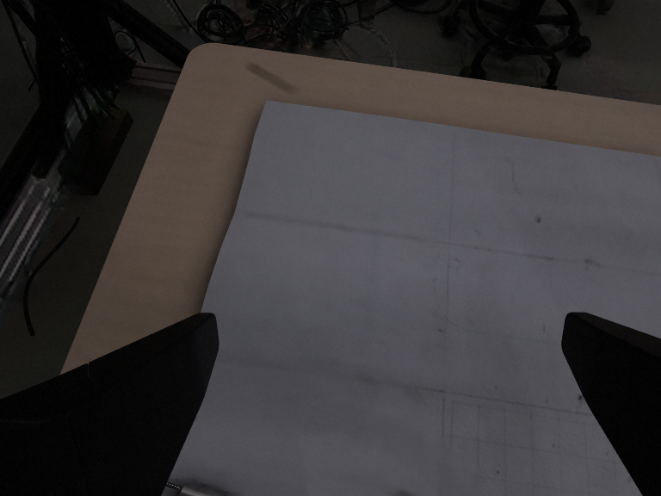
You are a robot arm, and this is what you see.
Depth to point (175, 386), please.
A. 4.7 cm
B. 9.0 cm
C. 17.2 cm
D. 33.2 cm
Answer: B
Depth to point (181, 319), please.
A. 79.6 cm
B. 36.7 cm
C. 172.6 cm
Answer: B
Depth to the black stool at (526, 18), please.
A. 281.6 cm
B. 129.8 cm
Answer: B
